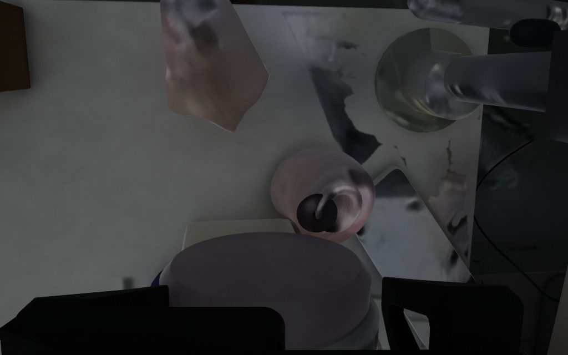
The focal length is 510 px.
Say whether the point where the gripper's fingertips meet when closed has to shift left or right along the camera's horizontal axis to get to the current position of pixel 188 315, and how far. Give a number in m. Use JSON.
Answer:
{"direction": "left", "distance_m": 0.021}

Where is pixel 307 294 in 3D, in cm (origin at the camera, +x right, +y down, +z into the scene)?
(0.9, 4.7, 20.4)

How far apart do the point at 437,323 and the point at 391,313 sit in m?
0.055

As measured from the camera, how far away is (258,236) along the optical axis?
0.275m

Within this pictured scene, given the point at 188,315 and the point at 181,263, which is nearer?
the point at 188,315

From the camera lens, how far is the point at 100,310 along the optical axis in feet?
0.436

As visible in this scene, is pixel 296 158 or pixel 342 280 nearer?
pixel 342 280

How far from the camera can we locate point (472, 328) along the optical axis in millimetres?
138

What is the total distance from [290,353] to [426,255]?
359 mm

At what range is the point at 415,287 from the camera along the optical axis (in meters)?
0.166

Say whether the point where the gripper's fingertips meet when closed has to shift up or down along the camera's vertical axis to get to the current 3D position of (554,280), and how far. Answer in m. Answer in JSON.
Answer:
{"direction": "down", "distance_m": 0.167}

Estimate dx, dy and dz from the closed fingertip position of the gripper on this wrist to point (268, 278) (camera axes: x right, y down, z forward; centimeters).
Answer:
(-0.3, -0.7, 0.3)

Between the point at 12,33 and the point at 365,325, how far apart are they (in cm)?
30.5

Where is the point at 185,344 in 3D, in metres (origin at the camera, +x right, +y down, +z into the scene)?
(-0.023, 0.039, 0.120)

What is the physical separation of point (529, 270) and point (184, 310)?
1.114m

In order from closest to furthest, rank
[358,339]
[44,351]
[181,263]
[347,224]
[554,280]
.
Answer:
1. [44,351]
2. [358,339]
3. [181,263]
4. [347,224]
5. [554,280]

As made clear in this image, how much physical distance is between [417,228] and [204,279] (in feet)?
0.884

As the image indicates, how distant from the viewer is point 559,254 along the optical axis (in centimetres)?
118.3

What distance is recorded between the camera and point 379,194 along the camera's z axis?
0.430m

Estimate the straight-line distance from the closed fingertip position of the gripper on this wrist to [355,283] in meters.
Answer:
0.035

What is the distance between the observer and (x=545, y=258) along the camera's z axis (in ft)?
3.800

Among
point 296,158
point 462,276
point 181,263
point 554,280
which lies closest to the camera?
point 181,263

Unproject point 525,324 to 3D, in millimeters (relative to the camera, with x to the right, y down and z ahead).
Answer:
(522, 317, 1104)

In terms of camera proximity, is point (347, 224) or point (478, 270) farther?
point (478, 270)

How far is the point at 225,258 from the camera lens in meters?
0.240

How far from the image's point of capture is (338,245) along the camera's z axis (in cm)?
26.2
